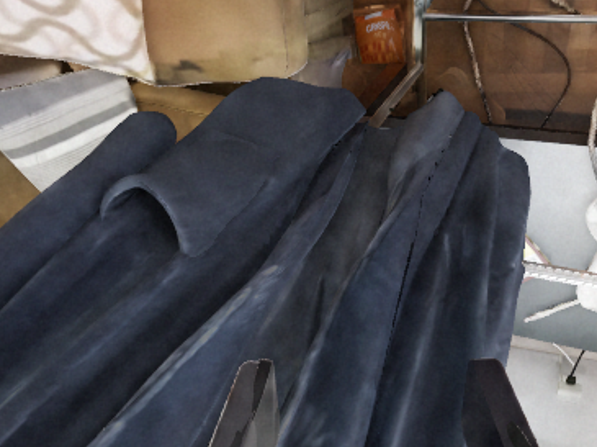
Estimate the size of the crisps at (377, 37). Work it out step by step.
Physical size ≈ 12.9 cm
Opposite edges: (356, 39), (400, 35)
Size in pixels = √((400 − 356)² + (39 − 35)²) = 44 px
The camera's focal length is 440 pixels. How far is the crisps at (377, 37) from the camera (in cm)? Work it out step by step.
Distance from the camera = focal length × physical size ÷ size in pixels = 440 × 12.9 ÷ 44 = 129.0 cm
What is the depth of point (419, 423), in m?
0.423
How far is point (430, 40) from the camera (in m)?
1.235
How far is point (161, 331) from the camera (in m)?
0.407
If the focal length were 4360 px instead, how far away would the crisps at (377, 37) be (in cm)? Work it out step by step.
Distance from the camera = focal length × physical size ÷ size in pixels = 4360 × 12.9 ÷ 44 = 1278.3 cm
